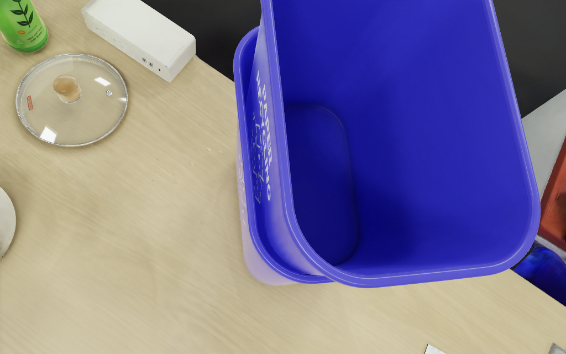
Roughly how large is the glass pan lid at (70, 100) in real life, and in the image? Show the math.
Real size: about 17.0 cm
Edge pixels: (16, 100), (127, 100)
Size in pixels = 127 - 16 = 111 px
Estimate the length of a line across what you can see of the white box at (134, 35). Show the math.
Real size: about 9.0 cm
Edge pixels: (124, 52), (153, 8)
Size in pixels = sqrt((153 - 124)^2 + (52 - 8)^2) = 53 px
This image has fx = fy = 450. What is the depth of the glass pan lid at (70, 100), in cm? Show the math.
Distance = focal length * real size / size in pixels = 450 * 17.0 / 111 = 68.9 cm
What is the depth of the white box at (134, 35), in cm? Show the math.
Distance = focal length * real size / size in pixels = 450 * 9.0 / 53 = 76.4 cm
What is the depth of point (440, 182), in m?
0.455
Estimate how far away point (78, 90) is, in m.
0.707
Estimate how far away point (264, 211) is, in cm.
44.0
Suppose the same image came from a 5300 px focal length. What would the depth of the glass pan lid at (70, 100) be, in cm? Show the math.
Distance = focal length * real size / size in pixels = 5300 * 17.0 / 111 = 811.7 cm
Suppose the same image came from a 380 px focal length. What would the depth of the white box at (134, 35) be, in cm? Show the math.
Distance = focal length * real size / size in pixels = 380 * 9.0 / 53 = 64.5 cm
